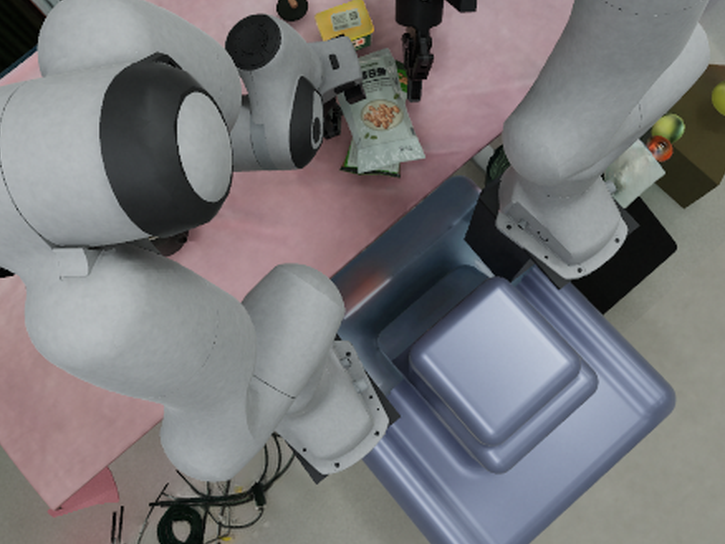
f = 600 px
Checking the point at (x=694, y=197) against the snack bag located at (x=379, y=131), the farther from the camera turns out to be the point at (x=694, y=197).
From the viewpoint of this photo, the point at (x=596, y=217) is 91 centimetres away.
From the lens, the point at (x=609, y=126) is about 62 centimetres away.
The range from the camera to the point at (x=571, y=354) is 94 centimetres.
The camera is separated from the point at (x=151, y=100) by 33 centimetres.
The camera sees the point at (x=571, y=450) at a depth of 127 centimetres.
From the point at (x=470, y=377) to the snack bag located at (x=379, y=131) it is 43 centimetres.
